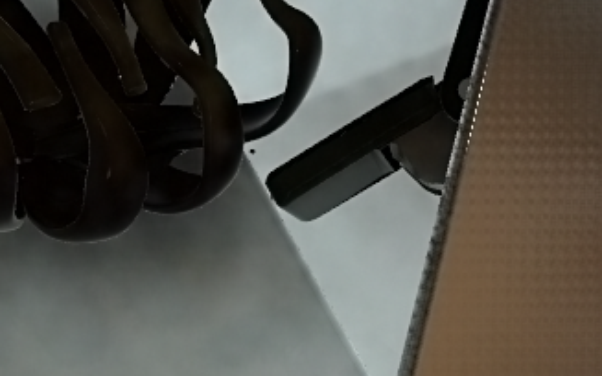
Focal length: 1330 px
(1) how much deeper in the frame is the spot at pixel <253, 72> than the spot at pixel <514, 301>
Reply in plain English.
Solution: The additional distance from the camera to the spot at pixel <253, 72>, beyond the spot at pixel <514, 301>, is 31.9 cm.
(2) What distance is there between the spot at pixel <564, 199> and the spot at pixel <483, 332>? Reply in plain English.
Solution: The spot at pixel <483, 332> lies at a distance from the spot at pixel <564, 199> of about 1.9 cm.
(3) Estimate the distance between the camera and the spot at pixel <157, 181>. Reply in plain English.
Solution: Relative to the camera, the spot at pixel <157, 181> sits at a depth of 28.8 cm.
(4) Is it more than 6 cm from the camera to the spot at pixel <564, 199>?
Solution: Yes.
